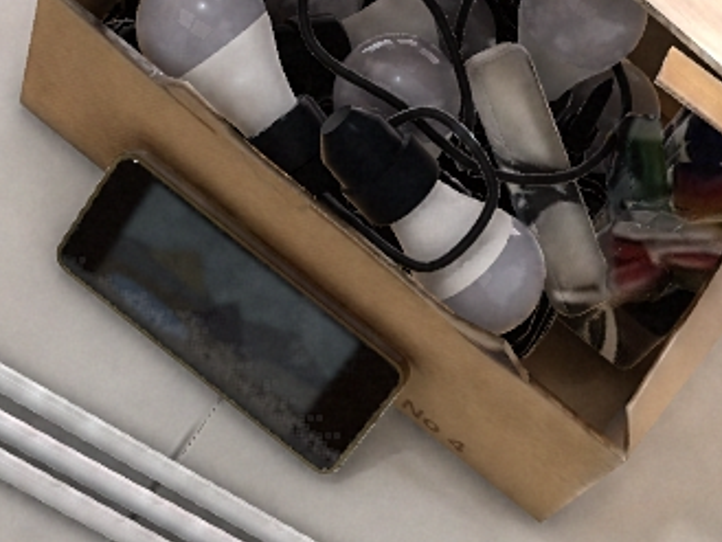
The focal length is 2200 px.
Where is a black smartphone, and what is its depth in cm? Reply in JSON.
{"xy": [284, 365], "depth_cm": 103.4}
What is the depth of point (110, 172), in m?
1.02
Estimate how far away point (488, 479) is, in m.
1.08
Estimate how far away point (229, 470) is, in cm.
104.7
